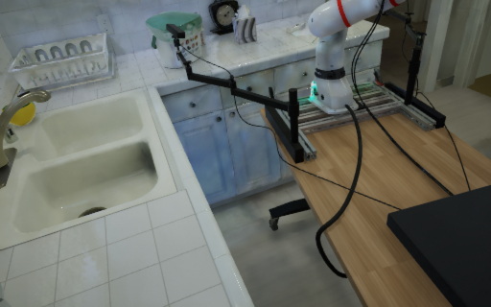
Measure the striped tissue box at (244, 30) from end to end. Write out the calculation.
Real size ≈ 13.4 cm
Edge pixels: (243, 18), (246, 43)
Size in the image = sqrt((246 - 243)^2 + (43 - 18)^2) = 25 px
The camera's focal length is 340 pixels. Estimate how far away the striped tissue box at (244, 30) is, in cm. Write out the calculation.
Distance from the camera = focal length * real size / size in the image = 340 * 13.4 / 25 = 182.2 cm
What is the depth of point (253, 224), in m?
2.08
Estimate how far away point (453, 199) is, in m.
0.93
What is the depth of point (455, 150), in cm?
116.9
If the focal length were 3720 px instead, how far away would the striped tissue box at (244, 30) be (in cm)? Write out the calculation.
Distance from the camera = focal length * real size / size in the image = 3720 * 13.4 / 25 = 1993.9 cm
